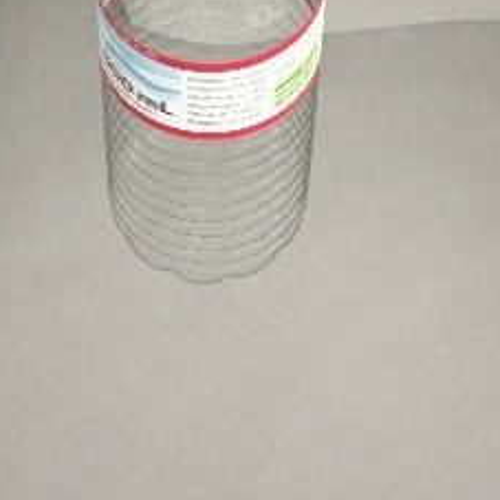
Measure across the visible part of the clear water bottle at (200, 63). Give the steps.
Physical span ≈ 6.1 cm
Opposite edges: (99, 63), (318, 63)
Apparent span = 318 − 99 = 219 px
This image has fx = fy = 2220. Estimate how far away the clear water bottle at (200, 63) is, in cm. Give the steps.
Distance from the camera = focal length × physical span ÷ apparent span = 2220 × 6.1 ÷ 219 = 61.8 cm
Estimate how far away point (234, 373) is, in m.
0.684
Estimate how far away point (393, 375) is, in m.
0.681
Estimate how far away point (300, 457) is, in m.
0.669
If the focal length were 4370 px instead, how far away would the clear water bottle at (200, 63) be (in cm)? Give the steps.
Distance from the camera = focal length × physical span ÷ apparent span = 4370 × 6.1 ÷ 219 = 121.7 cm
